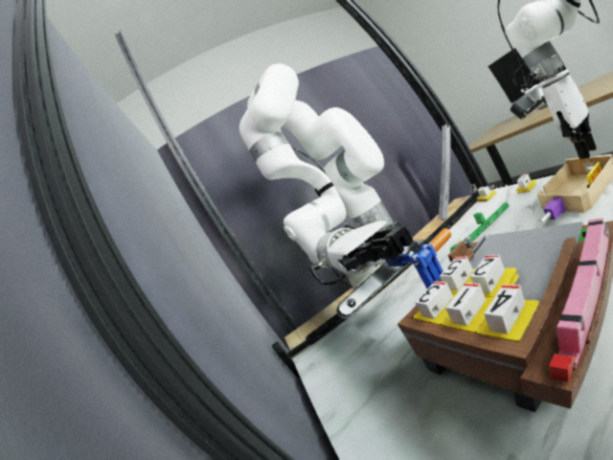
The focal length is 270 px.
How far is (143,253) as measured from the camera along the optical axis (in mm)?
239

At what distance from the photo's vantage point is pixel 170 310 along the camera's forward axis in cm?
22.4

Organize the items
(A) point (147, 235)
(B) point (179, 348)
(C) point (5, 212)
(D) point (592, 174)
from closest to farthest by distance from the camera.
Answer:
(C) point (5, 212), (B) point (179, 348), (A) point (147, 235), (D) point (592, 174)

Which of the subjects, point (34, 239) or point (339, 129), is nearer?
point (34, 239)

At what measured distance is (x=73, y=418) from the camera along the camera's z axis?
5.5cm

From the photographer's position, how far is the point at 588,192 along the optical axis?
0.282 m

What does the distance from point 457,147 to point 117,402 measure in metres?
0.914

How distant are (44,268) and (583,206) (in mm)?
657

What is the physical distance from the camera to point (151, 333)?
121mm

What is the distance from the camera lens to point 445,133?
70.0 centimetres

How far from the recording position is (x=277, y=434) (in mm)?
228

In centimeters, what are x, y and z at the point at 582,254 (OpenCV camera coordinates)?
(23.1, 2.0, 13.9)

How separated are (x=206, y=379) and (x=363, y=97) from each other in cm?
106.5

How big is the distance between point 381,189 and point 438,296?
0.735 m

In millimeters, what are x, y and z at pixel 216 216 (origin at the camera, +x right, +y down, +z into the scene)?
(-273, -42, 789)

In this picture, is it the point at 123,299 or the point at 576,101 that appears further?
the point at 576,101

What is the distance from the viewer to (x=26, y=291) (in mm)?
69
